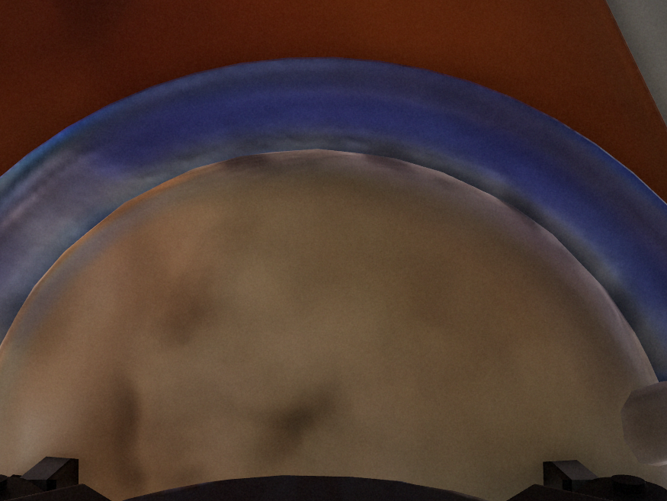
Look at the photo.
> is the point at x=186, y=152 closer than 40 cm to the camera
Yes.
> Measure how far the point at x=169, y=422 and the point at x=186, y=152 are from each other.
5.3 cm.
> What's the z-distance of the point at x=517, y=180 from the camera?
14.6 cm.
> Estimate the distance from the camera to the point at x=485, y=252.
13.9 cm.
